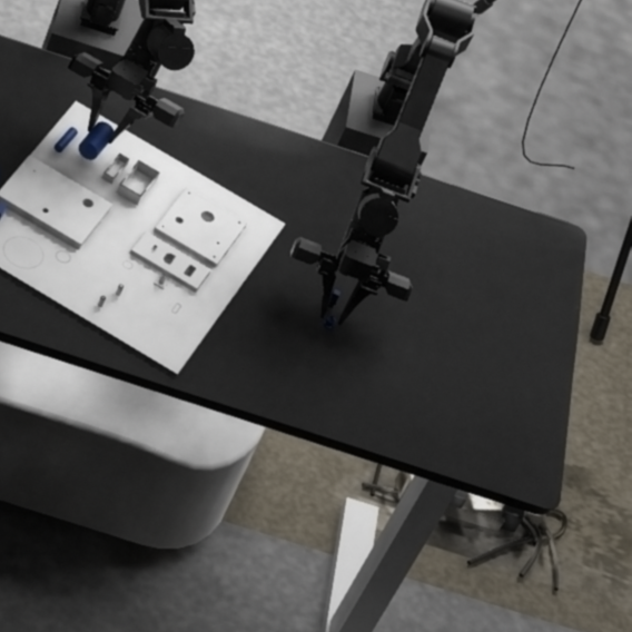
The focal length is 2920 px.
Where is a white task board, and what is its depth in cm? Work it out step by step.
Pixel: (119, 239)
Endpoints: (15, 171), (231, 300)
Span in pixels = √((231 - 15)² + (300 - 171)²) = 252 px
Physical span ≈ 38.1 cm
Depth = focal length · physical span / span in pixels = 2920 · 38.1 / 252 = 441.5 cm
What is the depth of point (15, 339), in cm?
426.6
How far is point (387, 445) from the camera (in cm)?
429.9
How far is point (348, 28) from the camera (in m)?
6.220
